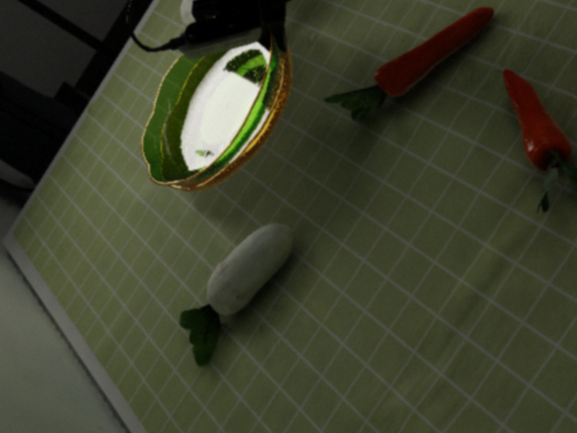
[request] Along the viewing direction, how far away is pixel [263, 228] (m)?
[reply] 1.34 metres
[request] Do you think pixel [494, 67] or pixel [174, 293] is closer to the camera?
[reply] Pixel [494, 67]
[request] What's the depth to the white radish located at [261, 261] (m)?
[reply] 1.33 metres
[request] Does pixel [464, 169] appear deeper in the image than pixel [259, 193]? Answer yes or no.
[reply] No
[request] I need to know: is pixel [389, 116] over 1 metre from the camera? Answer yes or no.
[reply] Yes
